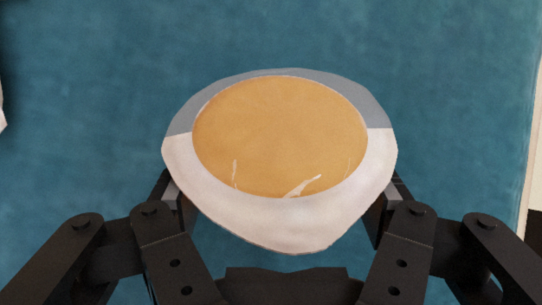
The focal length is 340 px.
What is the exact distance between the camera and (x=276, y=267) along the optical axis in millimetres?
256

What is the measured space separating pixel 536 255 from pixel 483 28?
0.826 ft

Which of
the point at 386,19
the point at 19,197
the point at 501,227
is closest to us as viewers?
the point at 501,227

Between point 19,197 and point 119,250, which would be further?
point 19,197

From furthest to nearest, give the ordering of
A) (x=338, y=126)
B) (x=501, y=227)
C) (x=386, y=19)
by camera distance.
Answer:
(x=386, y=19)
(x=338, y=126)
(x=501, y=227)

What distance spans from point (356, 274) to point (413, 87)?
15.3 centimetres

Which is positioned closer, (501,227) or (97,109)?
(501,227)

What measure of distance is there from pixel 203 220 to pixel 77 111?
0.119 m

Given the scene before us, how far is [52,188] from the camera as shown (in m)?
0.236

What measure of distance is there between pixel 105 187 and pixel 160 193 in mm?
142

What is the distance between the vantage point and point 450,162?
0.274 metres

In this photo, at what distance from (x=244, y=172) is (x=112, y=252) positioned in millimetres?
46

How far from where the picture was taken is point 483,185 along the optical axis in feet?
0.912

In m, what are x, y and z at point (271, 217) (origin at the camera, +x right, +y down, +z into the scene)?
(0.000, 0.020, 0.106)

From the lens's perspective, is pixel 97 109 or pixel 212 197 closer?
pixel 212 197

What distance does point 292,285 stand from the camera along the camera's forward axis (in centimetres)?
8.2

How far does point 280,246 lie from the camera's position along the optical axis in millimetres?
101

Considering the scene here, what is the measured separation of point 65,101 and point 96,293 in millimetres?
182

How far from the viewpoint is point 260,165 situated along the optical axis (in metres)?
0.113

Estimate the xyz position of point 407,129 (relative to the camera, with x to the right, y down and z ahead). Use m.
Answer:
(0.108, -0.018, 0.270)

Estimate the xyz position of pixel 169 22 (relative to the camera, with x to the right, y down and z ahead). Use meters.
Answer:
(-0.075, -0.095, 0.246)

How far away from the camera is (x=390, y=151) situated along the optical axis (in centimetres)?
12.7

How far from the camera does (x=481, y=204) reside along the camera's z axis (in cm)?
27.8
